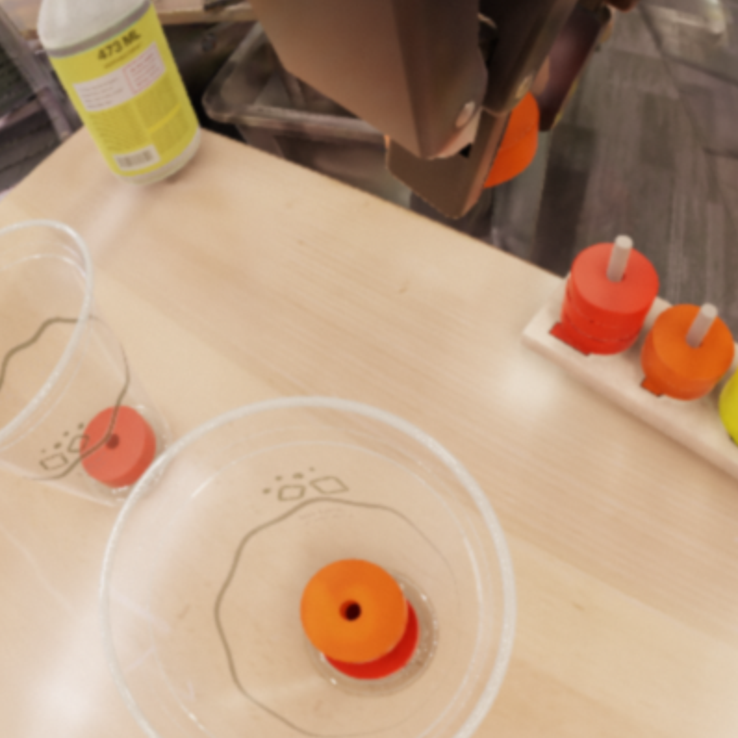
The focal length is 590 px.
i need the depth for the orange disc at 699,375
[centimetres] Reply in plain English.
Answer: The camera is 20.5 centimetres from the orange disc at 699,375.
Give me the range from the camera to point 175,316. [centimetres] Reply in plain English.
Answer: Roughly 30.0 centimetres from the viewpoint.
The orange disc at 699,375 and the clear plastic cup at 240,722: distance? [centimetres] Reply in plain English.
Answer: About 19.9 centimetres apart.
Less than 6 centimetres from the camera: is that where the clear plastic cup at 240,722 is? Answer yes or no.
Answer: no
